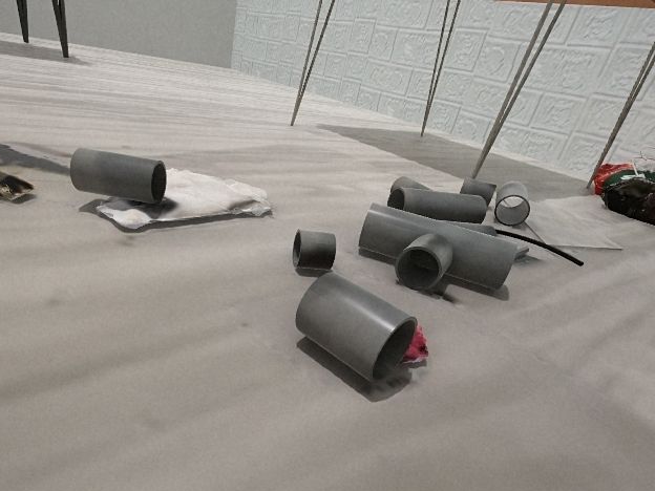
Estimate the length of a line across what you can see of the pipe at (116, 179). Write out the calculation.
Physical span ≈ 2.9 cm
Edge pixels: (114, 197), (121, 154)
Span in pixels = √((121 - 114)² + (197 - 154)²) = 44 px
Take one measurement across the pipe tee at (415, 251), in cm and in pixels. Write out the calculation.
Physical span ≈ 10.1 cm
Edge pixels: (360, 236), (506, 277)
Span in pixels = √((506 - 360)² + (277 - 236)²) = 152 px
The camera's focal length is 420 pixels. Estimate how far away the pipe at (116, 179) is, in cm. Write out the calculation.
Depth = focal length × physical span / span in pixels = 420 × 2.9 / 44 = 27.7 cm
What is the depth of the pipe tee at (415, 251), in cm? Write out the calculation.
Depth = focal length × physical span / span in pixels = 420 × 10.1 / 152 = 27.9 cm
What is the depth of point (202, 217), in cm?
31.7
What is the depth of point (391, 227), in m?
0.30
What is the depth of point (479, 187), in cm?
49.5
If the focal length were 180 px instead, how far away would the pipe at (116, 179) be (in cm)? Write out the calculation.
Depth = focal length × physical span / span in pixels = 180 × 2.9 / 44 = 11.9 cm
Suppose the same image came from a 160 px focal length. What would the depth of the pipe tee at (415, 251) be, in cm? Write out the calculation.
Depth = focal length × physical span / span in pixels = 160 × 10.1 / 152 = 10.6 cm
